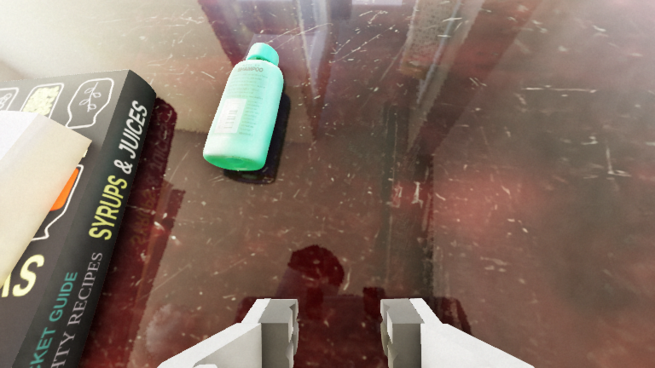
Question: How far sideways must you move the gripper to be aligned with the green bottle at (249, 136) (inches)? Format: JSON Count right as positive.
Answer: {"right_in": -2.1}

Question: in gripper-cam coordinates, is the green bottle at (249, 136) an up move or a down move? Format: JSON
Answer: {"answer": "up"}

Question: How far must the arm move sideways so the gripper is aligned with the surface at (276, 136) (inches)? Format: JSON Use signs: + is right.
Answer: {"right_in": -1.7}

